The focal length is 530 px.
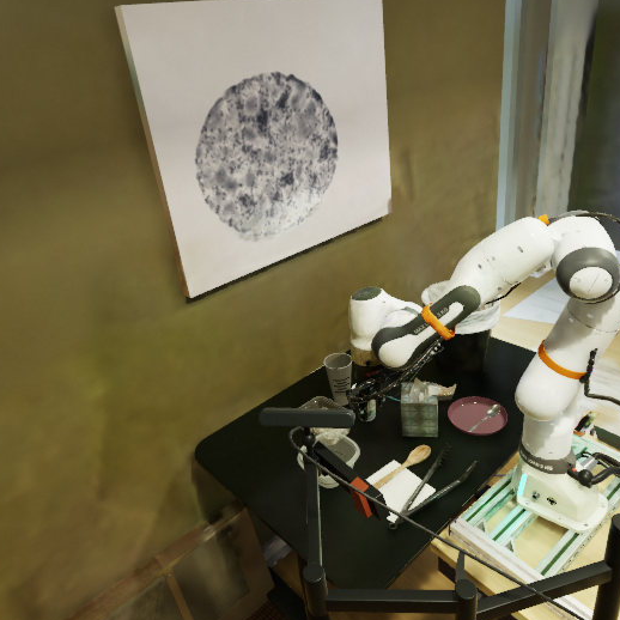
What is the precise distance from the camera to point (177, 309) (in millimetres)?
1617

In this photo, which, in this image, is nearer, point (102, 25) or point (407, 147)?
point (102, 25)

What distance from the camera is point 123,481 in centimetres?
166.5

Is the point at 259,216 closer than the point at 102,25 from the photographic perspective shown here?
No

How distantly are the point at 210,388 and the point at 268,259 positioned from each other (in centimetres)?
47.1

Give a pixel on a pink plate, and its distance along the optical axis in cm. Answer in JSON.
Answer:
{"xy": [473, 413], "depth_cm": 175.2}

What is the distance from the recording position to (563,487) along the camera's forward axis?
48.41 inches

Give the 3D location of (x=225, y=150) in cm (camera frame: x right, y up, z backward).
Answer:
(-24.1, 45.8, -152.5)

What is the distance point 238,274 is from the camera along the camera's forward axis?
1.679 m

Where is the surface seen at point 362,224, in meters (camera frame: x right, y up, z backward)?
(0.196, 0.322, -1.990)

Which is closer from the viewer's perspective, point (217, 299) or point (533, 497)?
point (533, 497)

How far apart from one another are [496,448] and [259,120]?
121.5 centimetres

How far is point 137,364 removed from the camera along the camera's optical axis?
1.580 meters

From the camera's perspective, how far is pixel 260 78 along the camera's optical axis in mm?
1533

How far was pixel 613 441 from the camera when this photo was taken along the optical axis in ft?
4.813

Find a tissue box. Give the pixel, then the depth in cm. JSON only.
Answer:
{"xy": [415, 414], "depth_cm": 165.3}

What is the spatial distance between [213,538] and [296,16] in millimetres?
1721

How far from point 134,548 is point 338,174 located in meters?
1.416

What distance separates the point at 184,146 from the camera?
1441 millimetres
